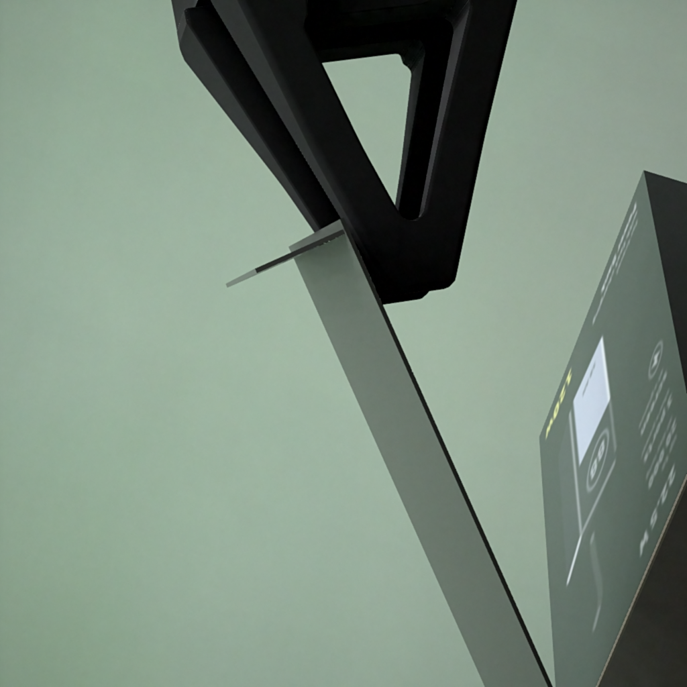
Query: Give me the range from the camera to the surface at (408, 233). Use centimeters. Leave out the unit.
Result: 49.2
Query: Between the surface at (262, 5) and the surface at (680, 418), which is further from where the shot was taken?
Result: surface at (680, 418)
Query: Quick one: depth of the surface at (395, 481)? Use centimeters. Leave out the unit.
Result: 54.2
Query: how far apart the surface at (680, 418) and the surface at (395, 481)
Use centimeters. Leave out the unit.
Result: 8.0
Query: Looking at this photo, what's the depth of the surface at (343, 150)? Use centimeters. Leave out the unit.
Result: 48.9
